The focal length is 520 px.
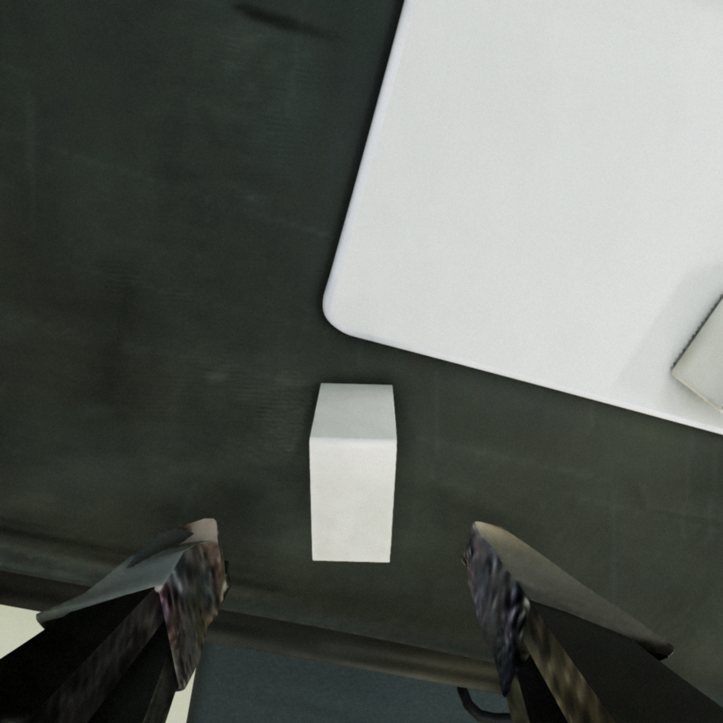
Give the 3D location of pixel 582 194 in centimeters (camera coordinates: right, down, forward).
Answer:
(5.5, -4.2, 13.0)

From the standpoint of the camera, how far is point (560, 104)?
4.83 inches

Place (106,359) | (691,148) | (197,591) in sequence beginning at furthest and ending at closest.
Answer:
(106,359)
(691,148)
(197,591)

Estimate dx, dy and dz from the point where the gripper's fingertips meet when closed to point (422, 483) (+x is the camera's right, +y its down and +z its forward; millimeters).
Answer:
(23, 0, 53)

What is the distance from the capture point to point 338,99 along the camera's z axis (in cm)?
12.8

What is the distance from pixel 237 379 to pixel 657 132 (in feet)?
0.421

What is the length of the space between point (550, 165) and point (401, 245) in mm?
41

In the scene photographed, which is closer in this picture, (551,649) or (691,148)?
(551,649)

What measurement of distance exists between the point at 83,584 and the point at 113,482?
46 mm

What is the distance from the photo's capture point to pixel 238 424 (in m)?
0.164

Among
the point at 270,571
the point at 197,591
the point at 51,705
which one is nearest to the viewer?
the point at 51,705

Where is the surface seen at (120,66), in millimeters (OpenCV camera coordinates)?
(-58, -71, 126)

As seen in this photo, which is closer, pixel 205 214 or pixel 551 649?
pixel 551 649

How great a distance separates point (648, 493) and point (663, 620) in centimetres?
6.0

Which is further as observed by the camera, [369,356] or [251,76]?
[369,356]

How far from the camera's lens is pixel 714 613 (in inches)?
7.55

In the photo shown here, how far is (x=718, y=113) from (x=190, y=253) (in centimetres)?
13.6

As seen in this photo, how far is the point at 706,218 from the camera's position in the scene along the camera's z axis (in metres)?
0.132

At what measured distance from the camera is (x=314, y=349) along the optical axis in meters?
0.154

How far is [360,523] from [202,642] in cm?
4.5

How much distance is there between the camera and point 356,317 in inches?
5.66

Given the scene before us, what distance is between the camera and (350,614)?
0.194m

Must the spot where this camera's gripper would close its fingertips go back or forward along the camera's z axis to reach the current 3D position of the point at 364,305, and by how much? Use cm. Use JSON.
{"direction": "forward", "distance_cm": 2.4}

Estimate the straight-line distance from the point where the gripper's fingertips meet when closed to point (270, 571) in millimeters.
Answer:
83

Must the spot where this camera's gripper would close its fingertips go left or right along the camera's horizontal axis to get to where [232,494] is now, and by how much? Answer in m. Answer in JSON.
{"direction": "left", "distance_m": 0.040}

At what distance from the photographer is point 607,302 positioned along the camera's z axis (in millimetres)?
141

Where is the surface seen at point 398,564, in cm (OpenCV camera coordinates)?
(1.3, 7.2, 18.5)
